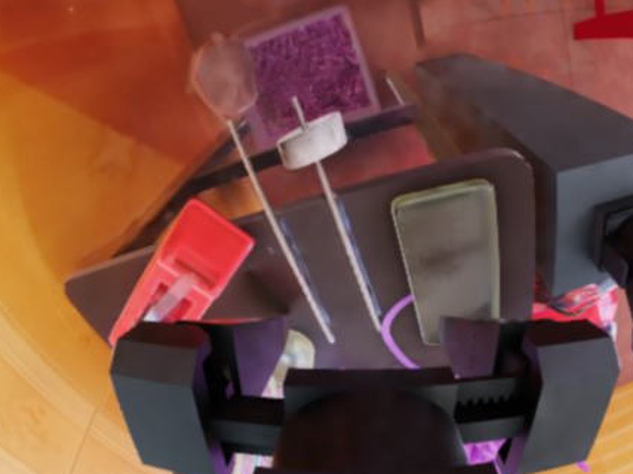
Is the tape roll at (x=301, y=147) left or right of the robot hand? Confirmed: left.
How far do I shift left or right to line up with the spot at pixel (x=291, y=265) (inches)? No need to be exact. That's 2 in left.
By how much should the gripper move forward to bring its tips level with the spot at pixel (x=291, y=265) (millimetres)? About 93 mm, forward only.
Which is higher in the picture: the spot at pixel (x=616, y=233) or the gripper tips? In the picture, the spot at pixel (x=616, y=233) appears higher than the gripper tips.
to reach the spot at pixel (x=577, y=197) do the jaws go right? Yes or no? yes
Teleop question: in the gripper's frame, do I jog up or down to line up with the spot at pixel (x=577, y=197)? Move up.
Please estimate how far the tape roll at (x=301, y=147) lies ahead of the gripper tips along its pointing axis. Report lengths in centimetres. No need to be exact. 4 cm.
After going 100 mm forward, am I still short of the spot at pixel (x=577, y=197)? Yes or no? no
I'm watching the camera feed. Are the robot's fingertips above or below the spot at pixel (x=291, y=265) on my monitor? In the image, the robot's fingertips are below the spot at pixel (x=291, y=265).
